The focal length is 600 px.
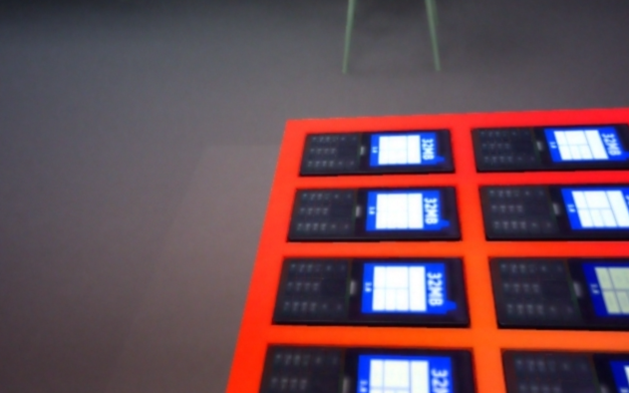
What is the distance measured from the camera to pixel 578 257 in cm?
42.2

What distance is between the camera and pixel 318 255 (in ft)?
1.50

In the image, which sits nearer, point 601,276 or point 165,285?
point 601,276

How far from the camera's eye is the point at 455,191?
485mm

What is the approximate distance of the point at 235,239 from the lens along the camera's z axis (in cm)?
166.7

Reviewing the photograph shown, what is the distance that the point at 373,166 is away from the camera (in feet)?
1.70

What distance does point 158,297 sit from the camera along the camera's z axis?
1.55 meters

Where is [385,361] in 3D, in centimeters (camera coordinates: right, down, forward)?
(4.5, 10.5, 38.1)

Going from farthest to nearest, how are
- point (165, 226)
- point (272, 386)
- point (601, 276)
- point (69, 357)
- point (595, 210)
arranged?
point (165, 226) > point (69, 357) > point (595, 210) > point (601, 276) > point (272, 386)

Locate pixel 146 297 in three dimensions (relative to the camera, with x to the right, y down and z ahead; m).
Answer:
(-0.435, 0.261, 1.551)

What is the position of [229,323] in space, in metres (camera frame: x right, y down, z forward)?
(-0.206, 0.309, 1.461)

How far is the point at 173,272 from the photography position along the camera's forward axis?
1603 mm

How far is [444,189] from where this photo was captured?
488 mm

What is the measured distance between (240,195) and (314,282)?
138.8 cm

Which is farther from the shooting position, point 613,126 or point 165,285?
point 165,285

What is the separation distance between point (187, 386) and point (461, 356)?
1091 mm

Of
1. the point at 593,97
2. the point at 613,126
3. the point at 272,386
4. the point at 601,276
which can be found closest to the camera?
the point at 272,386

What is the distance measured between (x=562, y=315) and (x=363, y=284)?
132mm

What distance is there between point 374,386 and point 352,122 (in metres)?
0.28

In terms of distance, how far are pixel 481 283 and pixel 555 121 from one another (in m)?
0.20

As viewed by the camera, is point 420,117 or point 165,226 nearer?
point 420,117

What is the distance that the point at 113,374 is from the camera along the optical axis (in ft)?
4.57

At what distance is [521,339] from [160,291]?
1.30m
